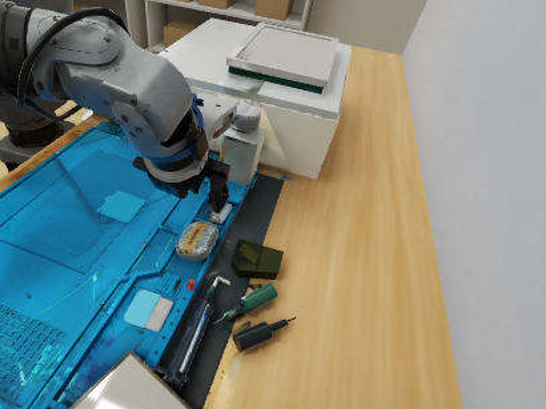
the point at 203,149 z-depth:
266 millimetres
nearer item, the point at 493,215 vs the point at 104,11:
the point at 104,11
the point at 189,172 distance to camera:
283 millimetres
